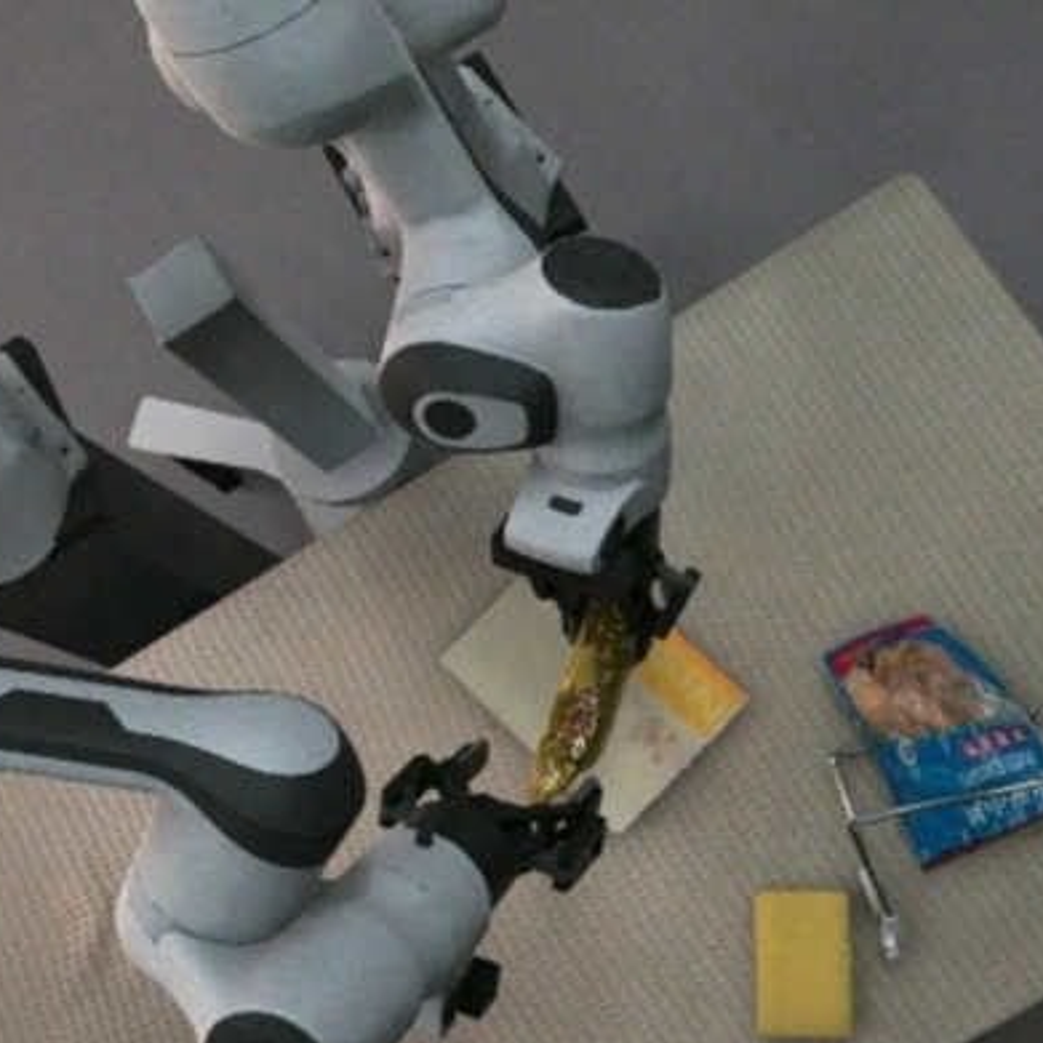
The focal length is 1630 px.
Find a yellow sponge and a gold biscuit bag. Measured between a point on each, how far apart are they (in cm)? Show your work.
Yellow sponge: at (788, 972), depth ≈ 121.3 cm
Gold biscuit bag: at (604, 692), depth ≈ 116.4 cm
Offset in the image plane ≈ 25.3 cm
Depth offset = 121.3 − 116.4 = 4.9 cm
Total distance = √(offset in the image plane² + depth offset²) = √(25.3² + 4.9²) = 25.8 cm
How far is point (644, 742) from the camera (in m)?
1.29
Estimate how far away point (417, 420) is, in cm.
97.9
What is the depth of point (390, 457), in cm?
182.2
